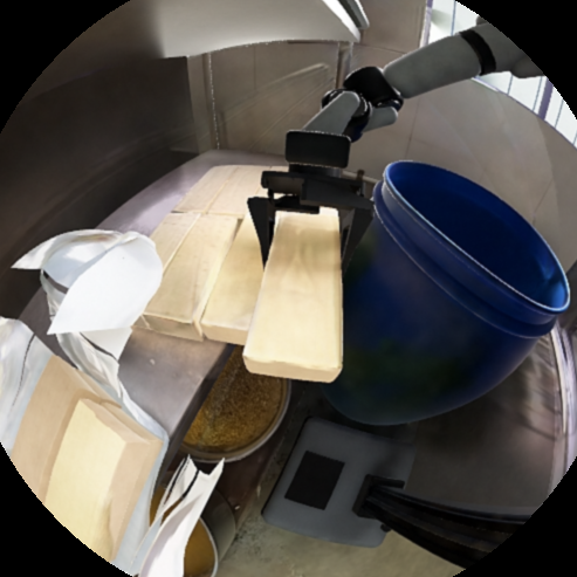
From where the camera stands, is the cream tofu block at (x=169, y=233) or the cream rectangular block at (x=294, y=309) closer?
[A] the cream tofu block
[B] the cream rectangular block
B
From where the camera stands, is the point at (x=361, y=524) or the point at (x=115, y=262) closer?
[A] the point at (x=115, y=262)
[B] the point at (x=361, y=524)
A
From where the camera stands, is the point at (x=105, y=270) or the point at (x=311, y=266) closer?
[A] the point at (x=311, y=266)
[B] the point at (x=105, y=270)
B
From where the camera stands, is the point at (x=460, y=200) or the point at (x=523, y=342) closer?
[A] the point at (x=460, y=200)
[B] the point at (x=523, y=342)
B
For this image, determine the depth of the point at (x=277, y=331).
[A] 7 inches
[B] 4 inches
A
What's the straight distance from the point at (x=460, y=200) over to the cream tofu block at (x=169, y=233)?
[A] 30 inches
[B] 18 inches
A
